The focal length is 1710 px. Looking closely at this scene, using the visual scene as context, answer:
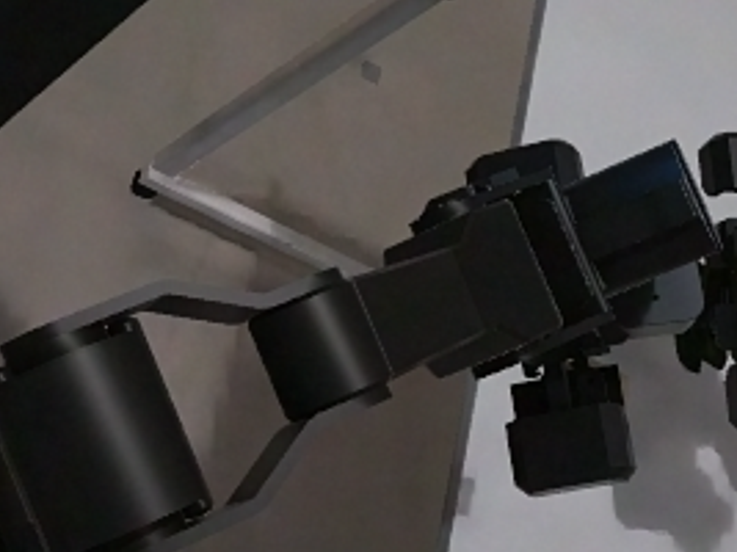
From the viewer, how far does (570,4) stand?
1295 mm

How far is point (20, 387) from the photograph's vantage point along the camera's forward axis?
20.96 inches

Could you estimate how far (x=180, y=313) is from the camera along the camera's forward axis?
0.587 metres

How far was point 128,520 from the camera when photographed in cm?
52.9

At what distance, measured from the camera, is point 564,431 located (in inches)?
35.03

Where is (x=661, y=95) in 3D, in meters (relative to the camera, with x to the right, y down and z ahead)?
(0.225, -0.139, 1.325)

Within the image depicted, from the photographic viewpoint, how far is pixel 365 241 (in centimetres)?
207.6

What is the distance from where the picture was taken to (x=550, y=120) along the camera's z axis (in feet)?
4.099

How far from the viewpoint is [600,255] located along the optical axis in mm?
781

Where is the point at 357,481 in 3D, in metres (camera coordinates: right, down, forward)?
(-0.013, 0.237, 1.972)

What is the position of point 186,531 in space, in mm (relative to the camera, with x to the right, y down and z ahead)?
(-58, 81, 545)

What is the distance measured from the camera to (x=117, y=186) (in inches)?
74.66
